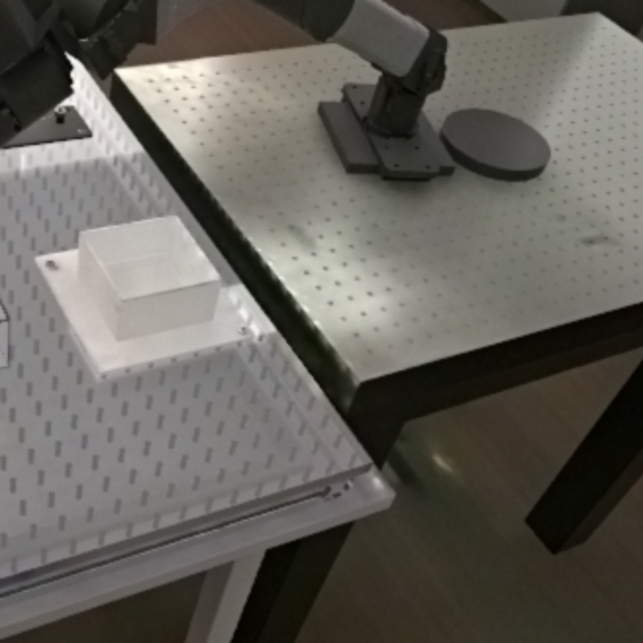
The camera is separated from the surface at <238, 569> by 977 mm.
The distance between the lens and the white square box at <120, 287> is 933 mm.
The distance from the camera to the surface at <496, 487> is 1930 mm.
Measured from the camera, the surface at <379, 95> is 1187 mm away.
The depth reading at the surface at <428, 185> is 1196 mm.
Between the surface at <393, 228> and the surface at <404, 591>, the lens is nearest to the surface at <393, 228>.
